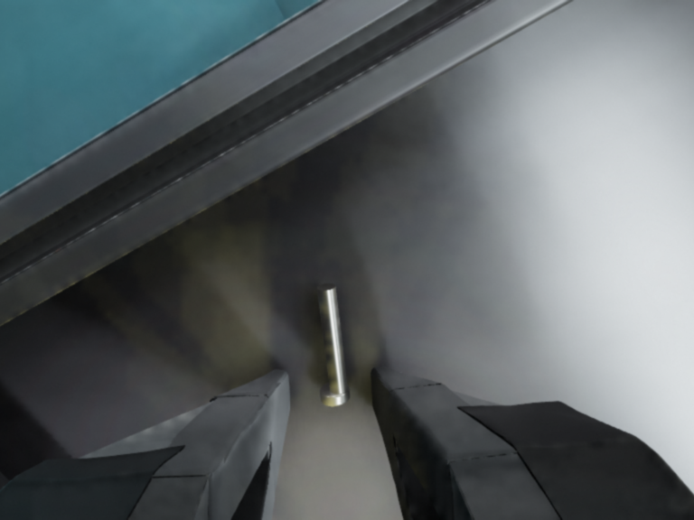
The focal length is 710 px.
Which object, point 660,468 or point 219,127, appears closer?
point 660,468

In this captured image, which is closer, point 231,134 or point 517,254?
point 231,134

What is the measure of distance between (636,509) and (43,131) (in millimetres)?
115

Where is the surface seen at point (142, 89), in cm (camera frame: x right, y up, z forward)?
(-3.6, 3.0, 12.7)

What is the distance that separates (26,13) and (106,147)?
0.092ft

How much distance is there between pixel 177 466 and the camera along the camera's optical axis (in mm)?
95

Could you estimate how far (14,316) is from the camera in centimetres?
13.6

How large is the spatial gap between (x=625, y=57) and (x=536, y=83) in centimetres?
1.7

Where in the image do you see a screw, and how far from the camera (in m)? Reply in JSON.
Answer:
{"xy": [332, 336], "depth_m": 0.154}

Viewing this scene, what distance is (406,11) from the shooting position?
118 mm

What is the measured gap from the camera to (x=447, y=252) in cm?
15.1

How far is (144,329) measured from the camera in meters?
0.159

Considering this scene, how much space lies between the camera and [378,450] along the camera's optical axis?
0.174 meters

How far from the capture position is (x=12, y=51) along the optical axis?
127 mm

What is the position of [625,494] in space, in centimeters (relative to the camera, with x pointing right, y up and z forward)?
(3.3, -2.8, 8.3)

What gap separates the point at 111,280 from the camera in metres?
0.154

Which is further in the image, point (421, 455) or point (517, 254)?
point (517, 254)

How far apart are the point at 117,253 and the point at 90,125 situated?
0.024m
